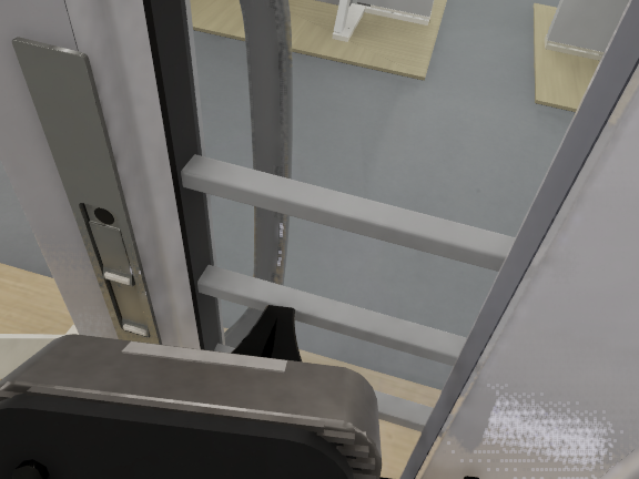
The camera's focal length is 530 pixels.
The estimated depth of the spot at (x=579, y=185) from the camera is 10.6 centimeters.
The estimated depth of the spot at (x=123, y=132) from the camera is 19.7 centimeters.
The estimated depth of the spot at (x=632, y=253) from the camera is 11.0 centimeters.
The estimated depth of the spot at (x=75, y=65) from the camera is 17.7 centimeters.
The estimated depth of the spot at (x=551, y=285) from the camera is 12.3 centimeters.
The estimated depth of the spot at (x=150, y=380) from the camera is 10.8 centimeters.
